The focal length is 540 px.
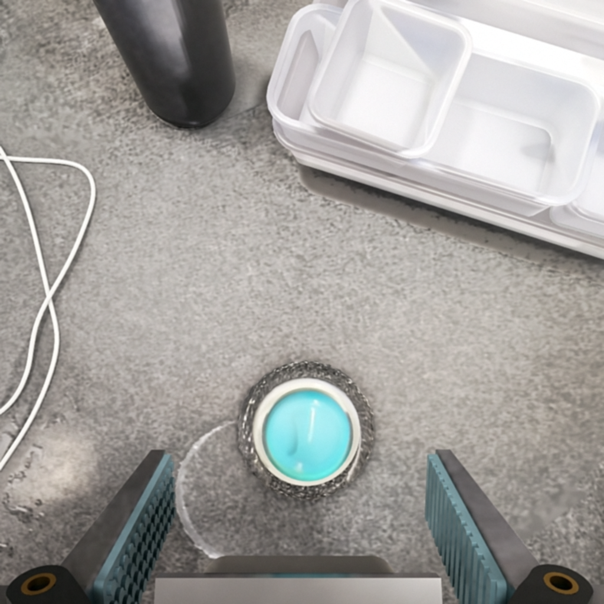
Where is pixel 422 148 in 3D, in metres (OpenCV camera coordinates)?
(0.066, -0.084, 0.295)

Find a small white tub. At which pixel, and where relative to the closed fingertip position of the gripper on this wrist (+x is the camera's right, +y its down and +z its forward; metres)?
[380, 65], offset (0.051, -0.211, 0.167)

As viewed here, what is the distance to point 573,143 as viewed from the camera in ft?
1.114

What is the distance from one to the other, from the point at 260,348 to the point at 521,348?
181 millimetres

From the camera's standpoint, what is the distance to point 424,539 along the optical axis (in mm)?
352

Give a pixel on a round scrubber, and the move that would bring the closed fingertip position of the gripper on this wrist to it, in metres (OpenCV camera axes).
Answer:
(311, 452), offset (0.006, 0.030, 0.128)

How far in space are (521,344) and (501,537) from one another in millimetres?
270

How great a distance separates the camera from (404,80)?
0.349 meters

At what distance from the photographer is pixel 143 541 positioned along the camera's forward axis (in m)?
0.137

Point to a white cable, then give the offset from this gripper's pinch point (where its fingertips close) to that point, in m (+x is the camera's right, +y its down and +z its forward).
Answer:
[22,192], offset (-0.196, -0.133, 0.194)

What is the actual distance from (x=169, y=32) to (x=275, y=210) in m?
0.136

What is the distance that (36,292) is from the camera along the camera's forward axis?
1.220 ft

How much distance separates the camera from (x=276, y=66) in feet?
1.049

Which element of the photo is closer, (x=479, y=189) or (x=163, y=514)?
(x=163, y=514)

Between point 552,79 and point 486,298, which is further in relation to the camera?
point 486,298

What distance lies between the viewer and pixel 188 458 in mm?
357

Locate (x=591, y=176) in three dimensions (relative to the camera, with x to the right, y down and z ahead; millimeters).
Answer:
(207, -90, 384)

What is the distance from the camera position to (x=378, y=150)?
0.314 m

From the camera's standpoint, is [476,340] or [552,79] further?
[476,340]

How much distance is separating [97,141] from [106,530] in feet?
1.080
